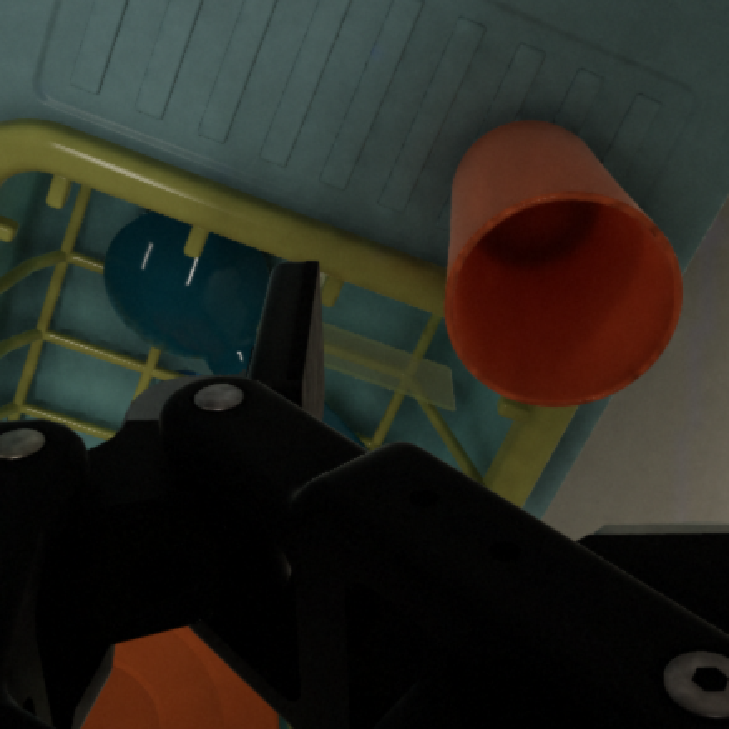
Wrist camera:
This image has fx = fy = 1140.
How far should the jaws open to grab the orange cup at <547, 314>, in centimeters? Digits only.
4.0
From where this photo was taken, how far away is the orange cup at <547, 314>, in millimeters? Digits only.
230
